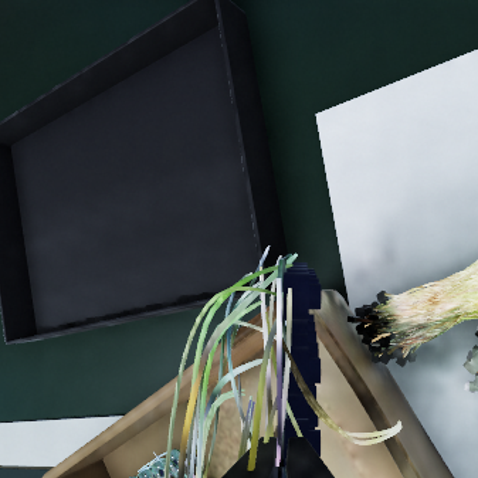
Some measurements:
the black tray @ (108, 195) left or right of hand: Left
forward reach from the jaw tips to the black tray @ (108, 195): 0.280 metres
